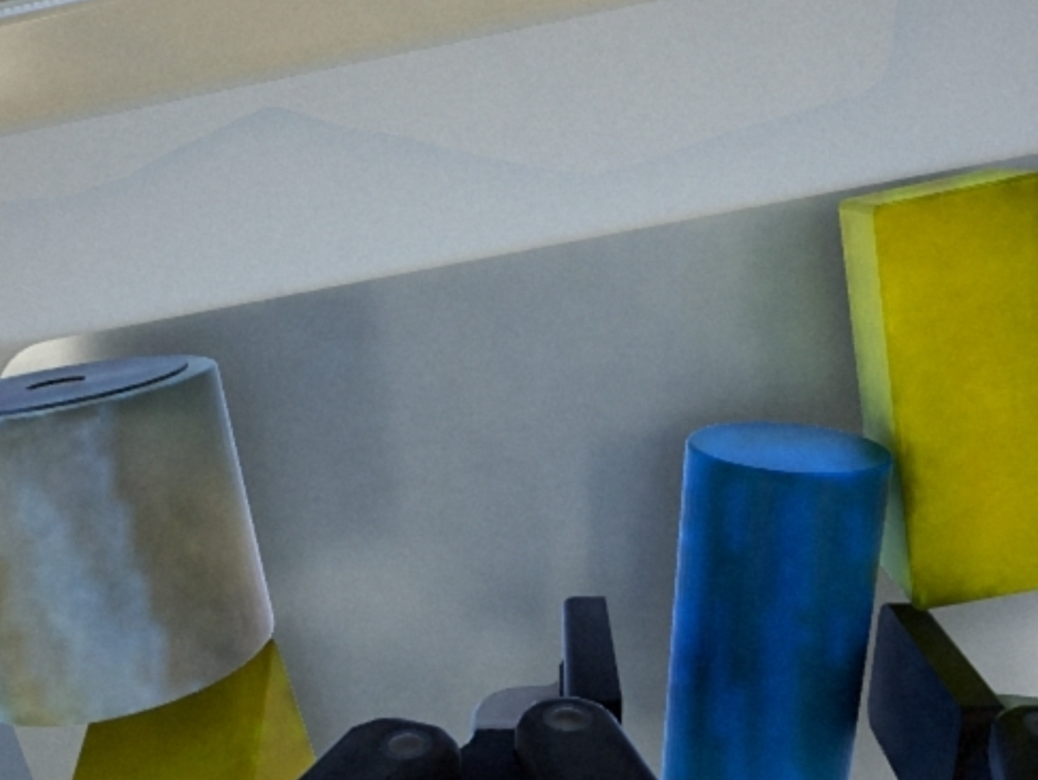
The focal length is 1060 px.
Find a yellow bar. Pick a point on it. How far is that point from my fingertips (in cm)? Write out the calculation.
Where the fingertips would meet: pixel (738, 649), depth ≈ 17.2 cm
Yellow bar: pixel (908, 259), depth ≈ 14.3 cm
Ahead = object depth − fingertip depth = 14.3 − 17.2 = -2.9 cm
Right of the fingertips ≈ 1.8 cm
Down from the fingertips ≈ -5.6 cm
Total distance = √(ahead² + right² + down²) = √((-2.9)² + 1.8² + (-5.6)²) = 6.6 cm
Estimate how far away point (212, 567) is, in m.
0.149
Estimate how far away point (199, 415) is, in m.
0.146
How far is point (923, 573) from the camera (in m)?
0.158
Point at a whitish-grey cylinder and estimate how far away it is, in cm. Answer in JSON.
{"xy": [109, 524], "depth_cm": 13.7}
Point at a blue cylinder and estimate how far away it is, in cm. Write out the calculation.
Position in the image: (761, 719)
Edges: (673, 625), (868, 642)
Size in the image = √((868 − 673)² + (642 − 625)²) = 196 px
Actual size ≈ 2.9 cm
Distance from the camera = focal length × actual size ÷ size in the image = 1060 × 2.9 ÷ 196 = 15.7 cm
